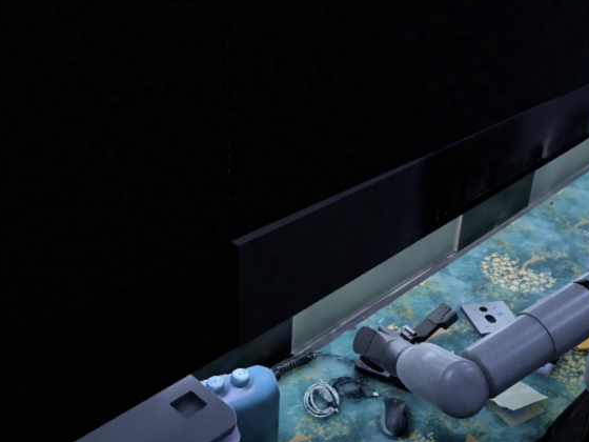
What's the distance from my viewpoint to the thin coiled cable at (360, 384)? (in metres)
1.632 m
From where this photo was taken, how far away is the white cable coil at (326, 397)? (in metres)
1.585 m
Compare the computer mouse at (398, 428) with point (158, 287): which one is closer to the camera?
point (158, 287)
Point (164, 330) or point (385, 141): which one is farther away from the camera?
point (385, 141)
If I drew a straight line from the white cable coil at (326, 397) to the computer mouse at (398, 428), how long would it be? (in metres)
0.176 m
